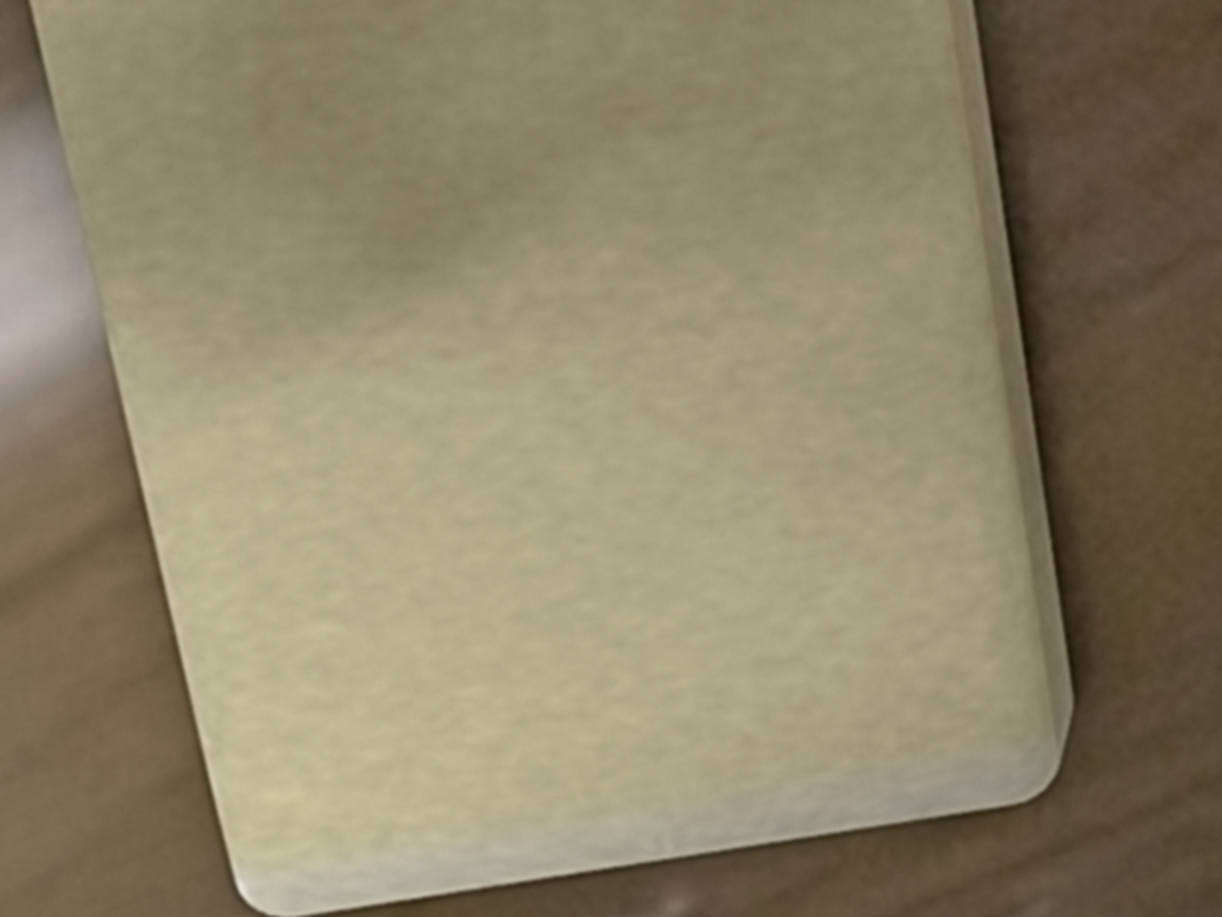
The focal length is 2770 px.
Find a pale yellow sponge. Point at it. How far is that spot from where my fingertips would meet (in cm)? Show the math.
Where the fingertips would meet: pixel (684, 779), depth ~ 15.2 cm
Pale yellow sponge: pixel (673, 173), depth ~ 22.1 cm
Forward = object depth - fingertip depth = 22.1 - 15.2 = 6.9 cm
Right of the fingertips ~ -0.1 cm
Down from the fingertips ~ -3.7 cm
Straight-line distance = sqrt(forward**2 + right**2 + down**2) = sqrt(6.9**2 + (-0.1)**2 + (-3.7)**2) = 7.8 cm
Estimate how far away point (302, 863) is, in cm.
23.7
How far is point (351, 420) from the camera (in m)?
0.226
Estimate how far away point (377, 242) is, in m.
0.223
